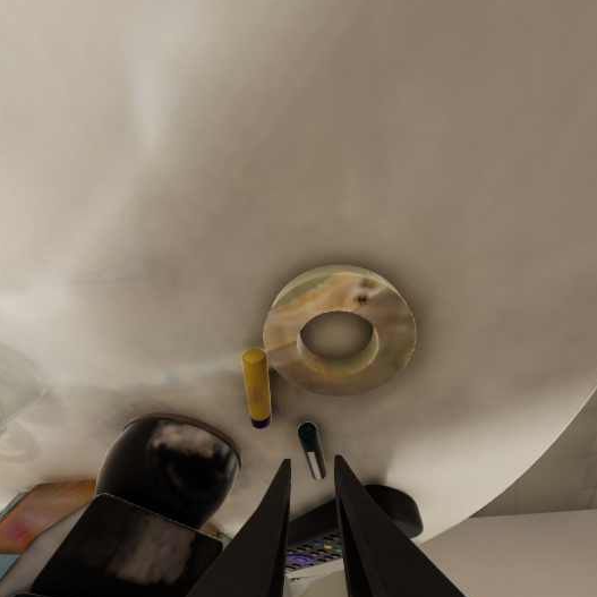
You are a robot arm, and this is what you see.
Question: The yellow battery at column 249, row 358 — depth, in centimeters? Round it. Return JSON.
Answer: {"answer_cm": 8}

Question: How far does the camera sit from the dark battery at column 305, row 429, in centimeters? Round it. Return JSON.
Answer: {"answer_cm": 10}

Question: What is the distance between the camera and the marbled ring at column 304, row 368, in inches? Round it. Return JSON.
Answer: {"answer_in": 3}

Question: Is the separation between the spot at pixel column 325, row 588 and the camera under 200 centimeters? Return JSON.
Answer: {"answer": true}

